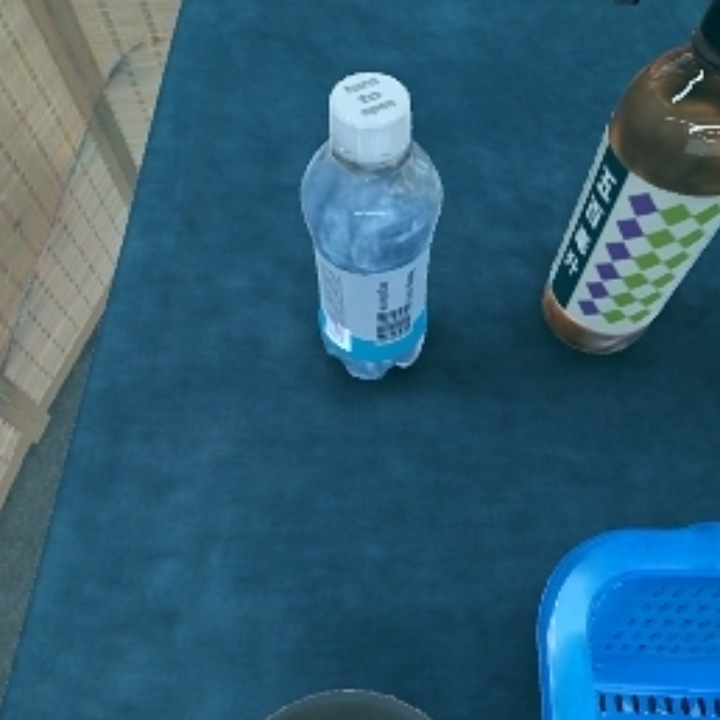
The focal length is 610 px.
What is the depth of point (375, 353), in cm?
32.3
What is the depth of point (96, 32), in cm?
100.4
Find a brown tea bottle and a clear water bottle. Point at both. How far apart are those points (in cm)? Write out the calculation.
Brown tea bottle: pixel (693, 180), depth: about 24.1 cm
Clear water bottle: pixel (361, 294), depth: about 28.0 cm
Offset in the image plane: about 13.8 cm
Depth offset = 28.0 - 24.1 = 3.9 cm
Straight-line distance = sqrt(offset in the image plane^2 + depth offset^2) = sqrt(13.8^2 + 3.9^2) = 14.3 cm
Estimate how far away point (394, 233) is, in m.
0.244
